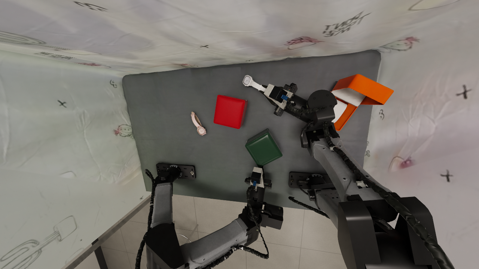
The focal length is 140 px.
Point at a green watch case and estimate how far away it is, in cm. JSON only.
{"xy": [264, 144], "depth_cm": 50.5}
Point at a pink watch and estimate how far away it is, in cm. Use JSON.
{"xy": [195, 120], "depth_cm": 59.3}
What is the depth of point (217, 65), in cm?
54.6
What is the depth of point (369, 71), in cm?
46.3
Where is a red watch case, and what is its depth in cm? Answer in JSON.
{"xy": [232, 107], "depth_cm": 49.4}
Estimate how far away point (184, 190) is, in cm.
72.2
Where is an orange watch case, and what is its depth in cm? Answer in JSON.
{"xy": [354, 92], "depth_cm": 44.8}
